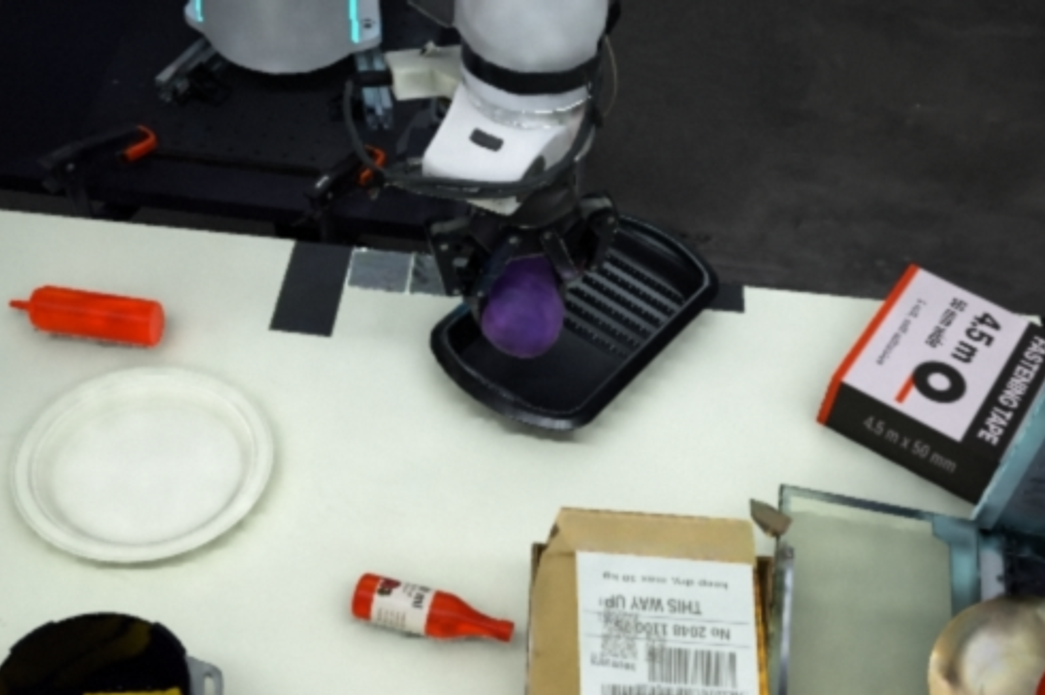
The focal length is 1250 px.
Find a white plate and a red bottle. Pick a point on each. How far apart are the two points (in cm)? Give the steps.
White plate: pixel (180, 427), depth ~ 94.5 cm
Red bottle: pixel (143, 331), depth ~ 96.3 cm
Gap across the image ~ 8.3 cm
Depth gap = 96.3 - 94.5 = 1.8 cm
Straight-line distance = sqrt(gap across the image**2 + depth gap**2) = sqrt(8.3**2 + 1.8**2) = 8.5 cm
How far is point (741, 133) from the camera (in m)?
2.457
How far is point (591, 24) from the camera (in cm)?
73.4
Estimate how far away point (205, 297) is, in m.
1.025
